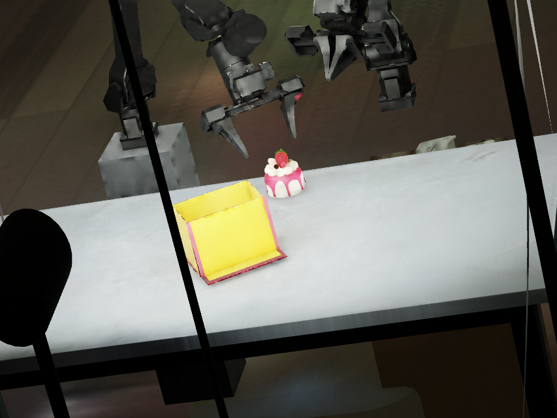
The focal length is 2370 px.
What's the distance from my viewpoint to point (207, 8)?
(1) 3.3 ft (2) 27.2 ft (3) 13.5 ft (4) 6.7 ft
3
Which has more distance from the camera: point (209, 374) or the strawberry cake at (276, 179)?
(1) point (209, 374) (2) the strawberry cake at (276, 179)
2
Tell me how far into the scene point (90, 309) sits, measured from the camera.
(1) 12.5 ft (2) 47.1 ft (3) 91.4 ft (4) 24.3 ft
1
From this vantage point, how far off is point (314, 201)?
(1) 13.2 ft (2) 24.7 ft (3) 7.0 ft
1
the depth at point (411, 386)?
(1) 8.3 ft (2) 14.7 ft
2
